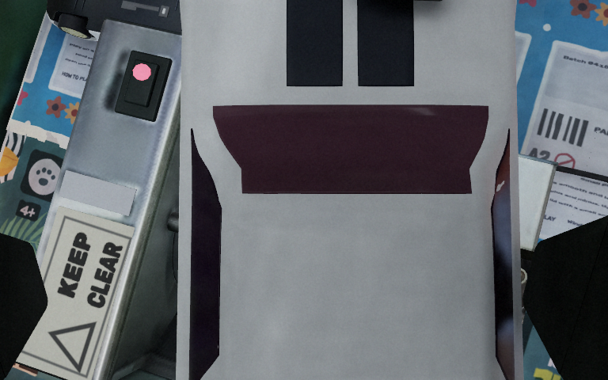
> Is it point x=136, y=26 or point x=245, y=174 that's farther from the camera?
point x=136, y=26
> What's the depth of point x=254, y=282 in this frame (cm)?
6.7
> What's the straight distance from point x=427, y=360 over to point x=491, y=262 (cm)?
1.5
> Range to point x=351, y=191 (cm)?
6.9
